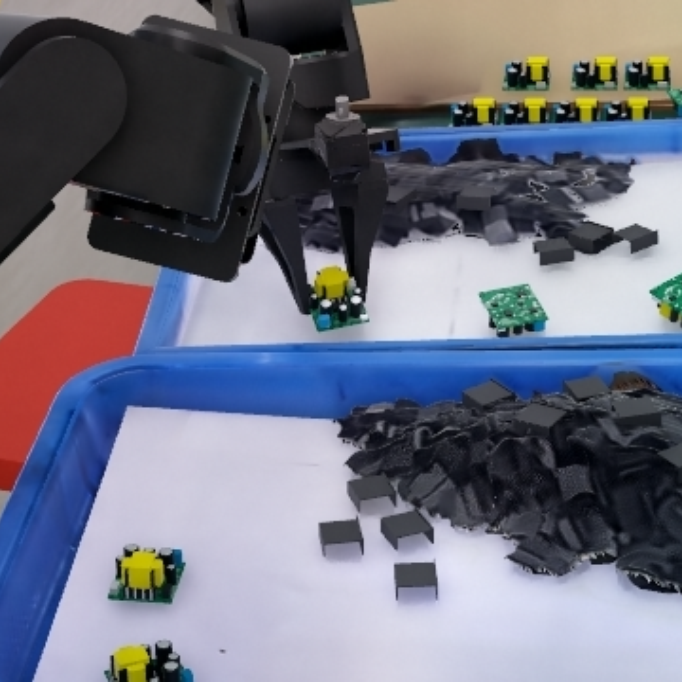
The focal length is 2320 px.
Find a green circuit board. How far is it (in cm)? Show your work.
Pixel: (514, 311)
Endpoints: (489, 315), (541, 305)
Span in pixels = sqrt((541 - 489)^2 + (315 - 305)^2) = 53 px
Actual span ≈ 3.3 cm
Distance = focal length * actual span / span in pixels = 2320 * 3.3 / 53 = 144.5 cm
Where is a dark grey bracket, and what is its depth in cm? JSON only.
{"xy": [582, 232], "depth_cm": 150.5}
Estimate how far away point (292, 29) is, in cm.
135.5
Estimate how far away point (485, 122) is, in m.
1.717
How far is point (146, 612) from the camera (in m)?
1.138
